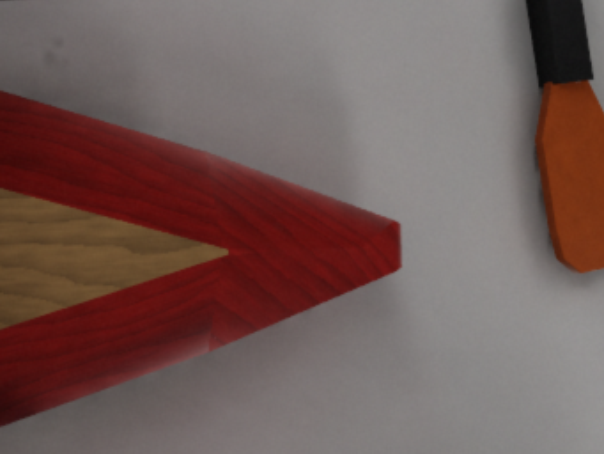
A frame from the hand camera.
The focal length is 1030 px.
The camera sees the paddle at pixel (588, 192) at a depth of 27.6cm.
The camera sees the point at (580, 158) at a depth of 27.6cm.
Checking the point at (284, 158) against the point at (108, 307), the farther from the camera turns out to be the point at (284, 158).
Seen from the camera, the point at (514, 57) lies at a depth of 27.8cm.
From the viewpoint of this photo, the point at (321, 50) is 25.7cm away.
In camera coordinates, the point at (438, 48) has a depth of 26.9cm.
